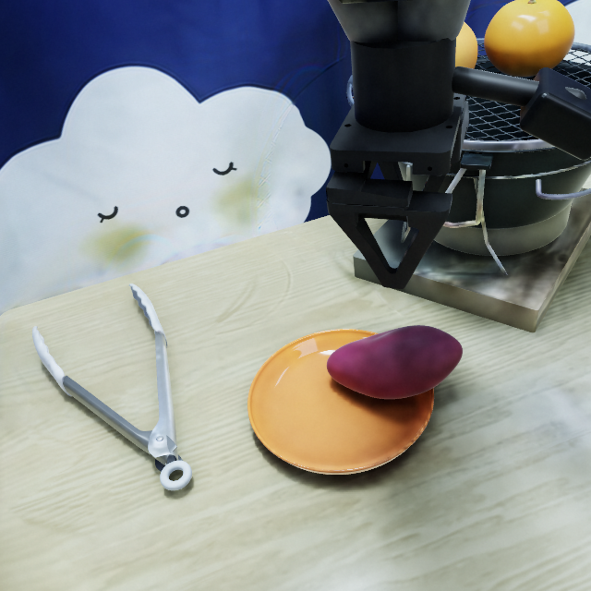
the purple sweet potato aperture needed = 5.5 centimetres
the purple sweet potato length estimate = 10.7 centimetres
the round wire grill at column 478, row 145 depth (from camera) = 43.3 centimetres
